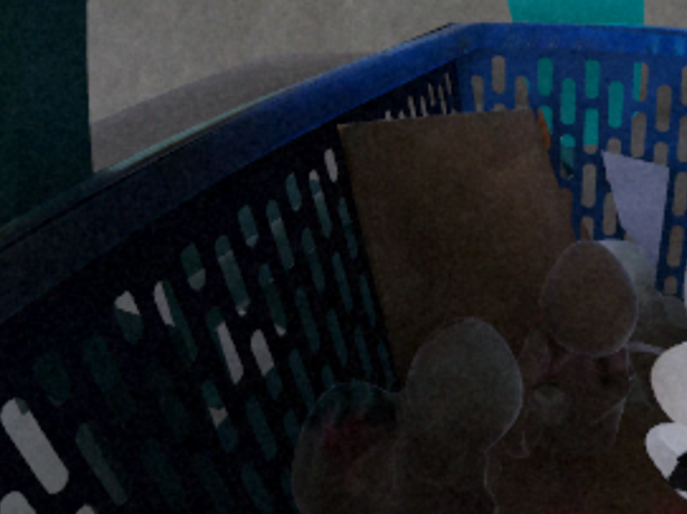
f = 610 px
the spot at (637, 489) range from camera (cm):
24.7
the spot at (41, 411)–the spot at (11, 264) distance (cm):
3.6
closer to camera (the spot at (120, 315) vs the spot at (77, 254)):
spot at (77, 254)
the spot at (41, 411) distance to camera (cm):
13.2
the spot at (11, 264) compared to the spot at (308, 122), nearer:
spot at (11, 264)
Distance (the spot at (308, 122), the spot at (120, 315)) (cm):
10.2
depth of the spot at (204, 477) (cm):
22.9
